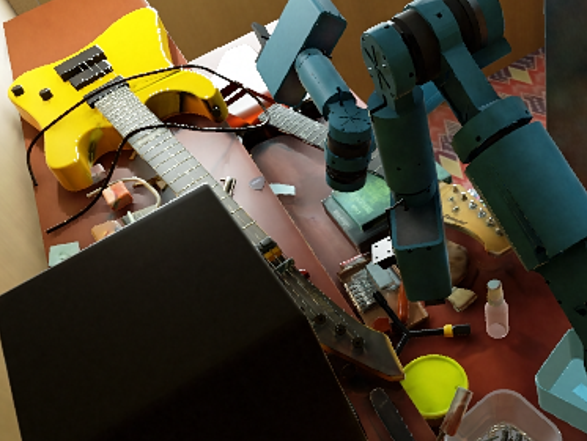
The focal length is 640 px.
1. nearer the camera? the cable plug at (458, 407) or the black loudspeaker at (121, 427)
black loudspeaker
2. i need the depth for the spot at (483, 90)
Report lengths in centimetres. A rough figure will do.
49
3. Of the translucent plastic tub at (504, 402) and the spot at (469, 59), which is a longer way from the camera?
translucent plastic tub at (504, 402)
4. How far from the camera would you say the spot at (416, 164) is? Report lengths in centimetres. A rough figure will do.
56
5. Would the spot at (203, 377) be farther from the viewpoint than the spot at (397, 155)? Return a boolean.
false
6. Range to the spot at (54, 203)? Report lengths in centimetres. A rough figure will do.
98
